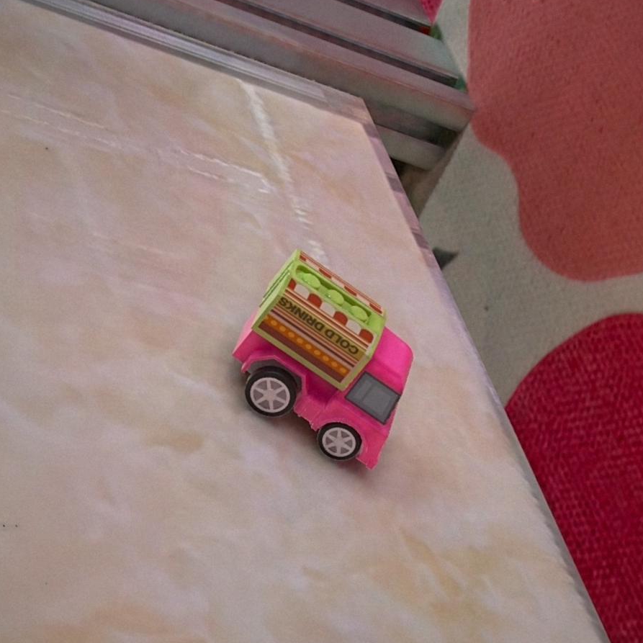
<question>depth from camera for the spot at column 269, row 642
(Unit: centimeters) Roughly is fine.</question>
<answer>55 centimetres</answer>
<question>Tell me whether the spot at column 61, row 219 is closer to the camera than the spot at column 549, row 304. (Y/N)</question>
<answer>Y</answer>
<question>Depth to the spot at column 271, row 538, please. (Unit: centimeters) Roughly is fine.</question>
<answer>58 centimetres</answer>
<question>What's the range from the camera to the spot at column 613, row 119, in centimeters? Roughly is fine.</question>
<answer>78 centimetres</answer>
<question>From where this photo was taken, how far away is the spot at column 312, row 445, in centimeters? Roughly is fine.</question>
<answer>62 centimetres</answer>
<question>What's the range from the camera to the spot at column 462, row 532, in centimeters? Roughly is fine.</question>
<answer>64 centimetres</answer>
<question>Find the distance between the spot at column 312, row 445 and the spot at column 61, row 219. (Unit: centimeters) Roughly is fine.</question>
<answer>9 centimetres</answer>
